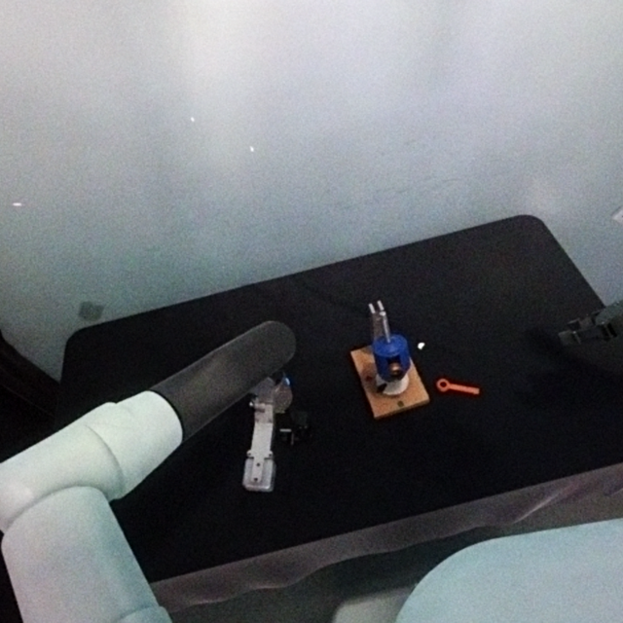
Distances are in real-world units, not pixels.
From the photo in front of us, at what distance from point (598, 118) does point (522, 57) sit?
0.904ft

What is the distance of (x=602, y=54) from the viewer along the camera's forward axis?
0.821 metres

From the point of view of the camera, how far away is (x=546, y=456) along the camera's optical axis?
79.4cm

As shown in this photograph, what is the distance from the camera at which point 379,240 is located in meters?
1.103

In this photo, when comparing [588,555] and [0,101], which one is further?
[0,101]

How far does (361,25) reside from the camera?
0.693 metres

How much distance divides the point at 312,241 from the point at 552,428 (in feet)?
2.055

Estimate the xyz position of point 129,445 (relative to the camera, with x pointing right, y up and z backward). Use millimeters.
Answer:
(-179, -132, -440)

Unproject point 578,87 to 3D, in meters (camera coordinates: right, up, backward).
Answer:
(0.519, 0.436, -0.867)

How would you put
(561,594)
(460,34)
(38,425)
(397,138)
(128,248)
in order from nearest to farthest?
1. (561,594)
2. (460,34)
3. (397,138)
4. (128,248)
5. (38,425)

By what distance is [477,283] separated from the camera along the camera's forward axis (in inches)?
40.06

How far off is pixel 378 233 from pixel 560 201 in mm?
480

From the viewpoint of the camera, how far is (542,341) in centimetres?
91.6

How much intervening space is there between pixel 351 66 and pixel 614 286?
132.4 cm

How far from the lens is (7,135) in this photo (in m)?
0.712

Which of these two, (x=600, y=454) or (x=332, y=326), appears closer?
(x=600, y=454)

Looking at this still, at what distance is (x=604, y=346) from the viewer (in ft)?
2.923

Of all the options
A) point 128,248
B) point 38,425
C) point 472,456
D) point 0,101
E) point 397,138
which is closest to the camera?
point 0,101

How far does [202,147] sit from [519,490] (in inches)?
32.46

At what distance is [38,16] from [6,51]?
0.236ft

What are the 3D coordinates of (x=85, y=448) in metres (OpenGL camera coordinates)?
(-0.213, -0.129, -0.420)

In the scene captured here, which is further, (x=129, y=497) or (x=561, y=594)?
(x=129, y=497)

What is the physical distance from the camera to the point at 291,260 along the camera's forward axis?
109.2 cm
